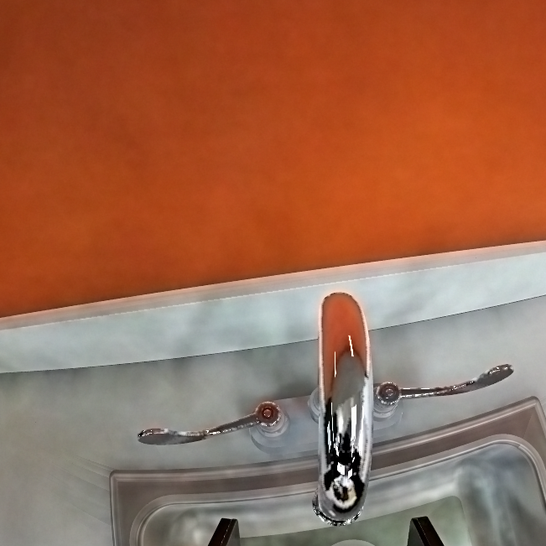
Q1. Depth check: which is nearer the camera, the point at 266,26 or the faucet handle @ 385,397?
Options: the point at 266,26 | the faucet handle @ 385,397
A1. the point at 266,26

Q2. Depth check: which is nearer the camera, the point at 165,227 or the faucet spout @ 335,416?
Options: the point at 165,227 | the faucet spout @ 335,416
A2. the faucet spout @ 335,416

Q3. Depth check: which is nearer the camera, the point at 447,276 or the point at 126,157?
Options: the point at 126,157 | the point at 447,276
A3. the point at 126,157

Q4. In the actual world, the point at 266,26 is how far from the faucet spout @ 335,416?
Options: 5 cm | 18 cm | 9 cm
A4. 18 cm

